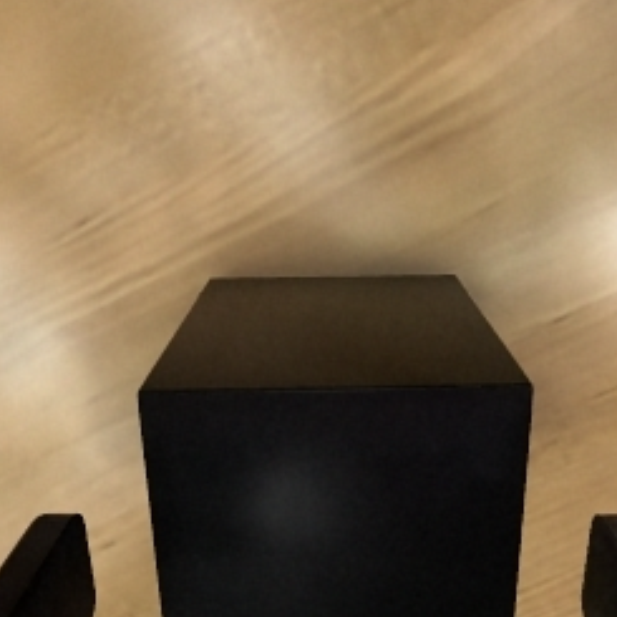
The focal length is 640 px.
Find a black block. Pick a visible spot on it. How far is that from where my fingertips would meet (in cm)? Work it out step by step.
Where the fingertips would meet: pixel (338, 508), depth ≈ 12.3 cm
Black block: pixel (316, 517), depth ≈ 11.3 cm
Forward = object depth − fingertip depth = 11.3 − 12.3 = -1.0 cm
Right of the fingertips ≈ -0.4 cm
Down from the fingertips ≈ -0.2 cm
Straight-line distance = √(forward² + right² + down²) = √((-1.0)² + (-0.4)² + (-0.2)²) = 1.1 cm
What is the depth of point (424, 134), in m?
0.161
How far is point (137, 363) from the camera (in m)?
0.178
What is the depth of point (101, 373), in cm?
17.8
